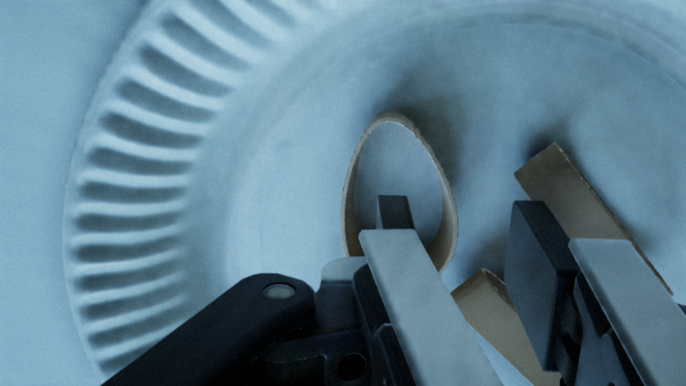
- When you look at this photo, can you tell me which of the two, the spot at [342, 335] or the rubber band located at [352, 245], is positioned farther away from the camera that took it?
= rubber band located at [352, 245]
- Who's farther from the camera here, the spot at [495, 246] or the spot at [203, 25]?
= spot at [495, 246]
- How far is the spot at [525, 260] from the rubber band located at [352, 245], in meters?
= 0.051
